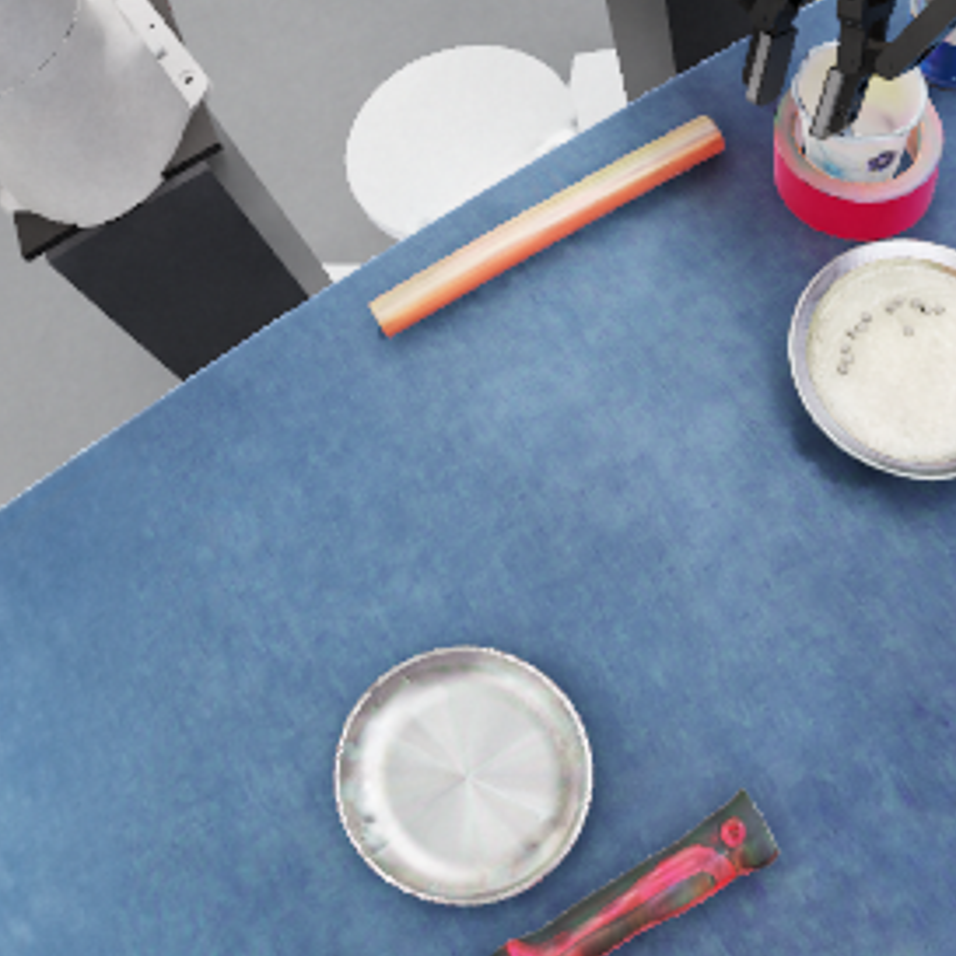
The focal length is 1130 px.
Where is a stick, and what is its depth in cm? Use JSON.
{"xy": [551, 225], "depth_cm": 66.4}
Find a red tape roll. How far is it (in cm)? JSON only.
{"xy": [849, 208], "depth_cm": 61.2}
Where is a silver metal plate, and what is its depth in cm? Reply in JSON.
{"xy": [485, 761], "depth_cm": 57.7}
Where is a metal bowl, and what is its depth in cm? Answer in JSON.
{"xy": [842, 278], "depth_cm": 59.2}
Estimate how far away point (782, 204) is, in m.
0.661
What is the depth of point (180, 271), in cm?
84.8
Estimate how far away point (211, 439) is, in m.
0.683
